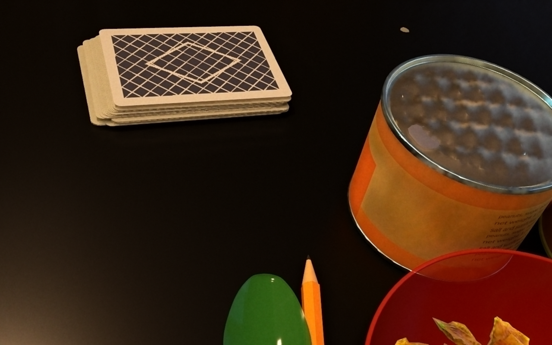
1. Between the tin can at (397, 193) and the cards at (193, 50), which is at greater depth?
the cards
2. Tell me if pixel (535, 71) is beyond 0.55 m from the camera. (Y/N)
N
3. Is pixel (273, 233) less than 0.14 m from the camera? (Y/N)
N
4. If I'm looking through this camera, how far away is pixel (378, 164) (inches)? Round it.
11 in
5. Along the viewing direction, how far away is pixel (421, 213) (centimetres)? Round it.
26 cm
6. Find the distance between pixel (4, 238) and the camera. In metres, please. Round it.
0.26 m
